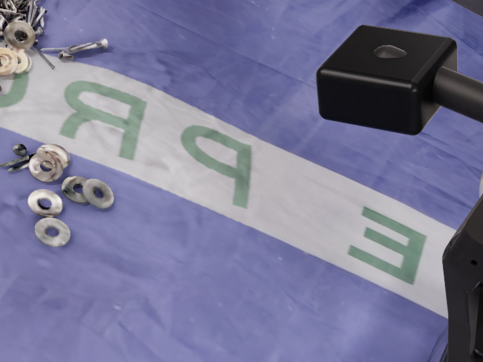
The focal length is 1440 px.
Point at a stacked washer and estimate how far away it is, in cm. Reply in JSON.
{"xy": [54, 159], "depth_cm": 68.6}
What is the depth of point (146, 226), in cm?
68.1
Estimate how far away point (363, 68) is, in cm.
53.1
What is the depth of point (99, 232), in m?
0.670
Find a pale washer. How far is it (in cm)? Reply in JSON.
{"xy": [43, 235], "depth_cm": 65.7}
